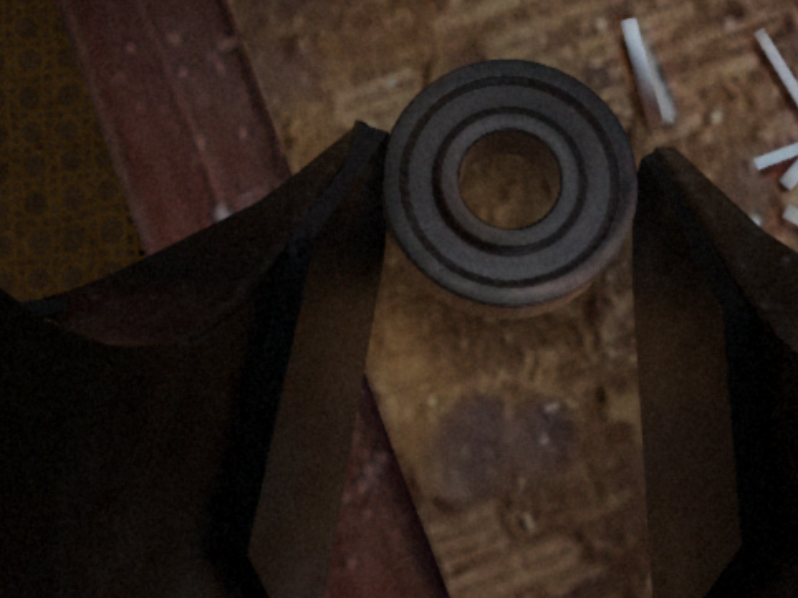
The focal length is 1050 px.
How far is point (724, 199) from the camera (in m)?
0.12
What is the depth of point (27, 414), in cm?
4.6
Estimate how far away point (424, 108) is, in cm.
14.8
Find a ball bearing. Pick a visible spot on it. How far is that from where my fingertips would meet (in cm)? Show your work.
Where the fingertips would meet: pixel (511, 130), depth ≈ 14.4 cm
Ball bearing: pixel (424, 148), depth ≈ 14.7 cm
Forward = object depth − fingertip depth = 14.7 − 14.4 = 0.3 cm
Right of the fingertips ≈ -1.2 cm
Down from the fingertips ≈ 0.2 cm
Distance = √(forward² + right² + down²) = √(0.3² + (-1.2)² + 0.2²) = 1.3 cm
